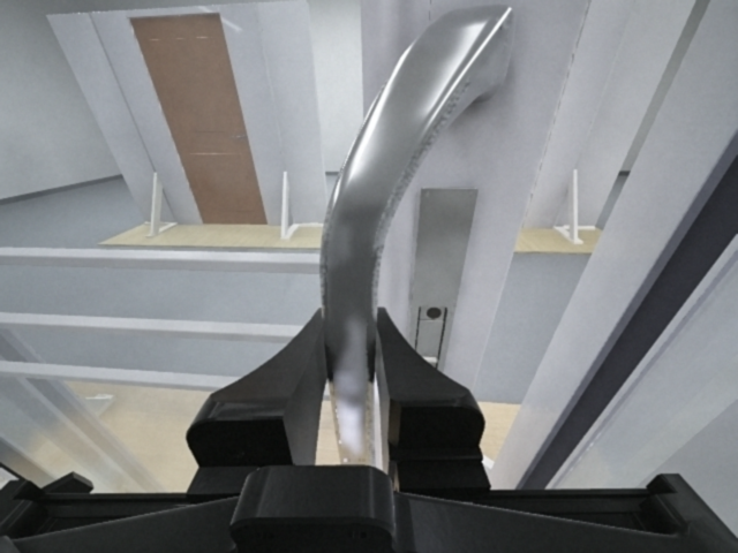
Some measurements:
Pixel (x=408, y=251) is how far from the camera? ~14.6 centimeters
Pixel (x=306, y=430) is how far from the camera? ~8.2 centimeters
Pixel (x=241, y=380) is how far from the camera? ~7.5 centimeters
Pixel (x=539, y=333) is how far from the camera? ~156.6 centimeters
